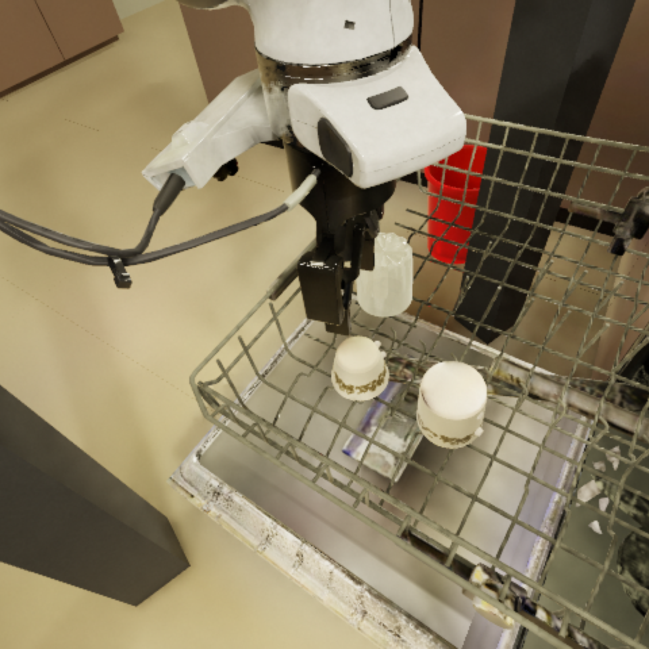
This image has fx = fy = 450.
- Need depth of the small floral cup at (442, 418) from the camera. (in cm) Round it.
- roughly 42 cm
- How wide is the small floral cup at (442, 418), so I know how far to open the claw in cm? Round it.
- roughly 6 cm
- Can you estimate how long the small floral cup at (442, 418) is in cm? Round it.
- roughly 9 cm
